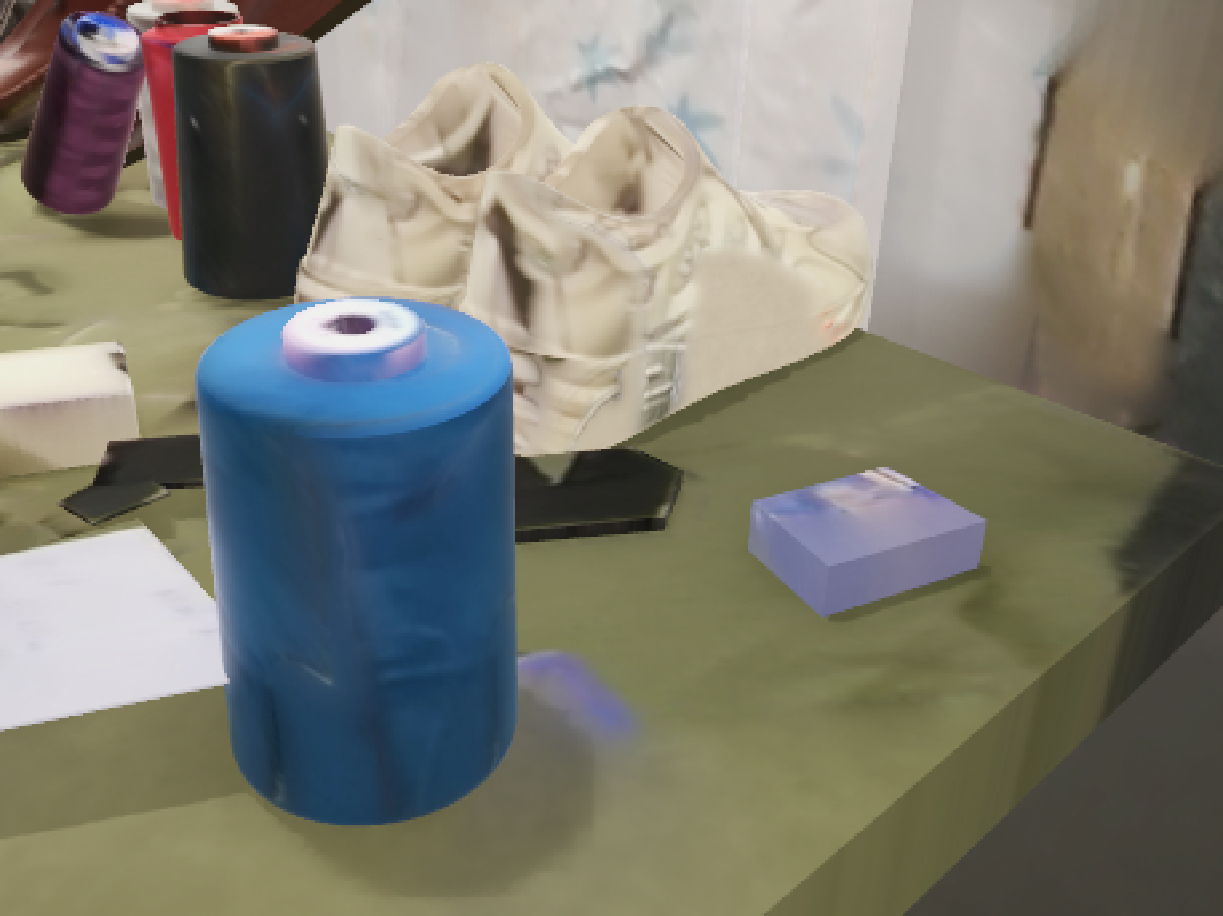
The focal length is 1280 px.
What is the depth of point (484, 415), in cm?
26.5
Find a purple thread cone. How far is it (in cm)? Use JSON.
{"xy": [86, 97], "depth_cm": 60.0}
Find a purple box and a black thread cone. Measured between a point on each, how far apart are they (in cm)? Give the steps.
Purple box: pixel (829, 551), depth ≈ 36.9 cm
Black thread cone: pixel (244, 108), depth ≈ 53.0 cm
Offset in the image plane ≈ 26.6 cm
Depth offset = 53.0 - 36.9 = 16.1 cm
Straight-line distance = √(offset in the image plane² + depth offset²) = √(26.6² + 16.1²) = 31.1 cm
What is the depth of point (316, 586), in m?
0.263
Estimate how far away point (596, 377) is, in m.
0.442
